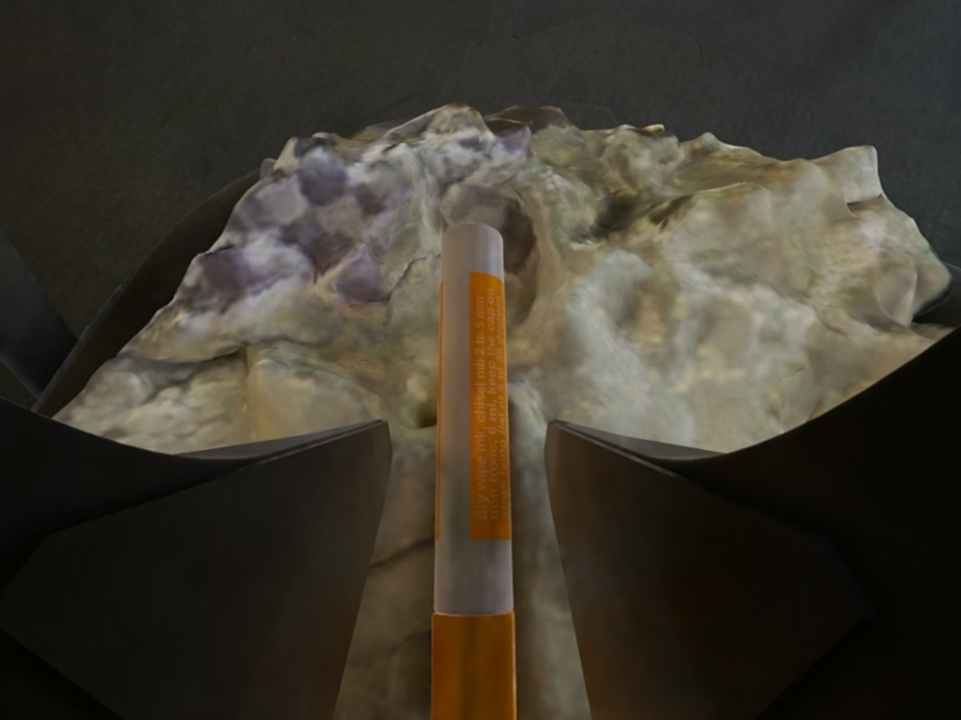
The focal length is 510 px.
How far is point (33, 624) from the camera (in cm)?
2.8
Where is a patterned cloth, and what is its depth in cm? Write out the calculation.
Position in the image: (355, 208)
Edge pixels: (171, 362), (468, 106)
Span in the image = √((468 − 171)² + (362 − 106)²) = 392 px
True span ≈ 14.8 cm
Depth = focal length × true span ÷ span in the image = 510 × 14.8 ÷ 392 = 19.3 cm
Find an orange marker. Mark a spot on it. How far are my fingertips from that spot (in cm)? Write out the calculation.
Where the fingertips would meet: at (467, 435), depth ≈ 11.9 cm
Orange marker: at (480, 560), depth ≈ 10.4 cm
Forward = object depth − fingertip depth = 10.4 − 11.9 = -1.5 cm
Right of the fingertips ≈ 0.3 cm
Down from the fingertips ≈ 2.3 cm
Total distance = √(forward² + right² + down²) = √((-1.5)² + 0.3² + 2.3²) = 2.8 cm
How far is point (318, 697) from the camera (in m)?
0.074
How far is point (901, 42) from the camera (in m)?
1.243
